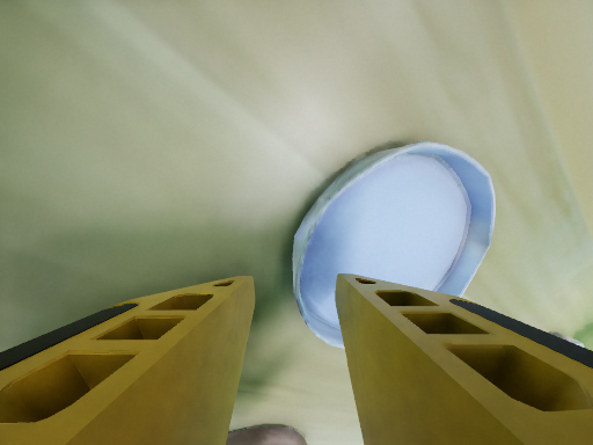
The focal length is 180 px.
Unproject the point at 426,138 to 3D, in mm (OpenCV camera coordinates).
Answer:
(61, -39, 85)

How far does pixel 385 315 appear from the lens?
0.04 metres

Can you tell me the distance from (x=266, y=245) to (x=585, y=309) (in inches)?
14.65

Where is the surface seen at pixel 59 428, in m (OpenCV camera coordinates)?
(-0.022, 0.019, 0.017)

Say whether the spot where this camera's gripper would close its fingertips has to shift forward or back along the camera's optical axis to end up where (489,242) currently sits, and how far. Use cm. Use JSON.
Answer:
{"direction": "forward", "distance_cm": 2.6}

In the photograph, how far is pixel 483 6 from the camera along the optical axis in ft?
0.23

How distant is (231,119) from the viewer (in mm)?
64

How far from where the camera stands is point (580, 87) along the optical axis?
97 mm

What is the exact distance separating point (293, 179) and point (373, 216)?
0.04 meters

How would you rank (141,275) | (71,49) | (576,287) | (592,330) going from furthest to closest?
(592,330)
(576,287)
(141,275)
(71,49)

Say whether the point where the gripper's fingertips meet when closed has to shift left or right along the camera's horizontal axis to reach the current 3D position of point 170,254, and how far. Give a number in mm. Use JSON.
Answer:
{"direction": "left", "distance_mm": 51}

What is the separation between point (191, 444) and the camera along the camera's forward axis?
0.109 feet

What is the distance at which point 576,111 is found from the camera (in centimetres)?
10.2

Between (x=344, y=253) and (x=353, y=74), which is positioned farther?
(x=344, y=253)

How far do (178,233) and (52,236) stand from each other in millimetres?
38

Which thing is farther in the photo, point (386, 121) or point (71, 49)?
point (386, 121)

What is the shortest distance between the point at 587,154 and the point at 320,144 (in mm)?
183

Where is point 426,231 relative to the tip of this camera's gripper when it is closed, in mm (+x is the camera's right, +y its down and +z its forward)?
(73, -23, 27)

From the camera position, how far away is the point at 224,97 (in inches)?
2.40

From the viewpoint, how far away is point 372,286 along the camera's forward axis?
0.179 ft

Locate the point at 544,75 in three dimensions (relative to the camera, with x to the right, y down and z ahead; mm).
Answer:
(122, -72, 89)

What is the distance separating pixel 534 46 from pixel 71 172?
193 mm

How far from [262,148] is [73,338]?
6.6 cm

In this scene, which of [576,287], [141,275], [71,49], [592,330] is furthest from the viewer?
[592,330]

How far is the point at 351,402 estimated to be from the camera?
0.15 m

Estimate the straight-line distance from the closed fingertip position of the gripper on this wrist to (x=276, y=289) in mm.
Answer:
21

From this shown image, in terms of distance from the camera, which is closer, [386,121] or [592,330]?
[386,121]
